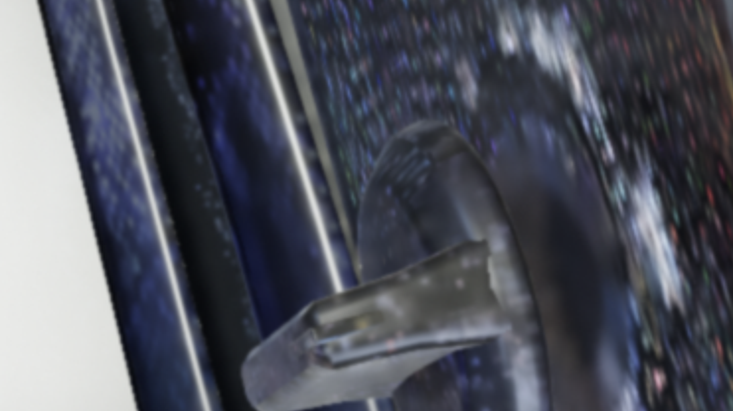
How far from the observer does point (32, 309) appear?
2.527 feet

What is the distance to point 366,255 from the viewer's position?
1.837 ft

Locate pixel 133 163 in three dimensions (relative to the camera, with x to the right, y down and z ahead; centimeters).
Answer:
(-3.7, -0.7, 76.8)

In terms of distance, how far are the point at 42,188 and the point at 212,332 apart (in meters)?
0.036

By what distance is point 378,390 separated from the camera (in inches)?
22.09

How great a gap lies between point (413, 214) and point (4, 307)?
0.240m

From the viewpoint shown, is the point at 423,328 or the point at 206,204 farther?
the point at 206,204

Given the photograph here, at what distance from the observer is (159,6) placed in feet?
2.537

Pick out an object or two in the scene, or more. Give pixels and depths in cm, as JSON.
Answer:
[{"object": "burner knob", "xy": [457, 305], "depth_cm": 53.0}]

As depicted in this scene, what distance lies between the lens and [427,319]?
0.529 meters

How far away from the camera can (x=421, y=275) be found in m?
0.530

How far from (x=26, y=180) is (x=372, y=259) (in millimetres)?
223

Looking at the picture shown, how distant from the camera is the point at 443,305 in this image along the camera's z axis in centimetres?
53.0

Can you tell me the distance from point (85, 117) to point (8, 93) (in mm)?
13

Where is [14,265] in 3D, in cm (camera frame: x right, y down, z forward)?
(-5.6, 1.0, 77.1)

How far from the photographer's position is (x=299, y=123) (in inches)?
29.93

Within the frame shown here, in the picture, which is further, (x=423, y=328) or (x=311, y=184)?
(x=311, y=184)
